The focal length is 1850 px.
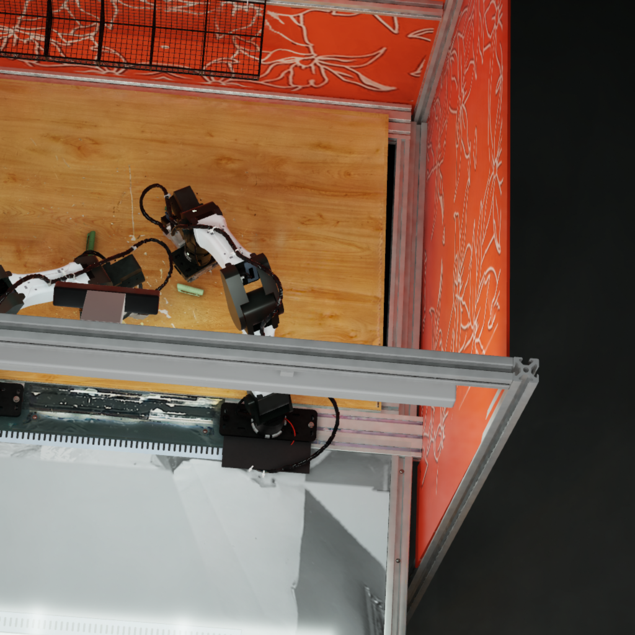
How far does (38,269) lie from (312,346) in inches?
49.19

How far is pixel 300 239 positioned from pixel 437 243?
32.2cm

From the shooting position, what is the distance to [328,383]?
9.351 ft

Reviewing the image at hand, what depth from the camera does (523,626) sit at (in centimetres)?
447.3

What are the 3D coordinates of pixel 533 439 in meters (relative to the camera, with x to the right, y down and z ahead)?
(0.546, 0.309, 4.667)

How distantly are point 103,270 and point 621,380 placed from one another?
169.5cm

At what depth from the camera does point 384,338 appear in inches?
155.89

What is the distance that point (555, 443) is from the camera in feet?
15.317

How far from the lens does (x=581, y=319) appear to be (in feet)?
15.787

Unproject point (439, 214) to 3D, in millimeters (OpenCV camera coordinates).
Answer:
(254, -213, 3835)

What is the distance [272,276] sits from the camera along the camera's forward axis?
3.457 metres

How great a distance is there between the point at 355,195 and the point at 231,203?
10.73 inches

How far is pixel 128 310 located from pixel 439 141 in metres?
1.227

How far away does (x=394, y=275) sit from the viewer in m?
3.986

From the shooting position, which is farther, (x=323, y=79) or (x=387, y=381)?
(x=323, y=79)

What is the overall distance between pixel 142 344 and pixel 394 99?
5.018ft

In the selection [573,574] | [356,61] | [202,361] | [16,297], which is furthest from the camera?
[573,574]

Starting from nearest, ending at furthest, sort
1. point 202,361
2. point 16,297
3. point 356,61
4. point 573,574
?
point 202,361 < point 16,297 < point 356,61 < point 573,574

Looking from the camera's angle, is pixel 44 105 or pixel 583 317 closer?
pixel 44 105

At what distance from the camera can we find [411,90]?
4115 millimetres

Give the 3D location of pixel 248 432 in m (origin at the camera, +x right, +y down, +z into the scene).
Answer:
(-0.141, 0.236, 3.791)

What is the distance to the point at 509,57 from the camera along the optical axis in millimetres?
3121

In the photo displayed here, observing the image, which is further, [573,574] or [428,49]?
[573,574]
